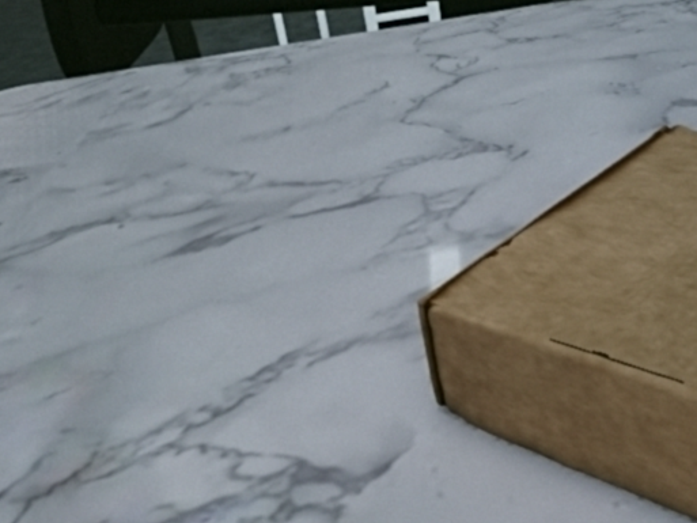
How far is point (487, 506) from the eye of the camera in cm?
20.6

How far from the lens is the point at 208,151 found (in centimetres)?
43.3

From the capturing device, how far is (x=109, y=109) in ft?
1.696

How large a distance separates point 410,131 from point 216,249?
0.110m

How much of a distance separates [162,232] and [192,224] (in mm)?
11

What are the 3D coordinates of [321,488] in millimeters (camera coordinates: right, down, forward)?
(-6, 51, 222)

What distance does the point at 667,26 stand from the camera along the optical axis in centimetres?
47.2

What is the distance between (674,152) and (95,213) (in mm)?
226

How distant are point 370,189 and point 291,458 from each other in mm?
152

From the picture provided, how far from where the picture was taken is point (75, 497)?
0.775 ft

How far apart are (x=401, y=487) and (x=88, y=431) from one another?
0.296ft

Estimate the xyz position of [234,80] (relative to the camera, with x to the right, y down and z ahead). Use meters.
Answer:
(-0.059, -0.094, 0.522)

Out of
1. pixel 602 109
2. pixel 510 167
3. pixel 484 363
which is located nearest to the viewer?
pixel 484 363

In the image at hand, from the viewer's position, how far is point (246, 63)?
1.799 ft

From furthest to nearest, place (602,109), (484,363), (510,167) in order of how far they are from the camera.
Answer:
(602,109) → (510,167) → (484,363)

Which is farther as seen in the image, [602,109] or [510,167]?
[602,109]

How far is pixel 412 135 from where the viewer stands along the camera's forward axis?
406 mm

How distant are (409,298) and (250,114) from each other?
0.205 m

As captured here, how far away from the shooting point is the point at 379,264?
1.023 ft

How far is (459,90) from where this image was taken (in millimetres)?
445

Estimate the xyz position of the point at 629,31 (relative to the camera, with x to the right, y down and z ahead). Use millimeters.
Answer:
(136, -111, 475)

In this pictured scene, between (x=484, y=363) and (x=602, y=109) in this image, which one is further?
(x=602, y=109)
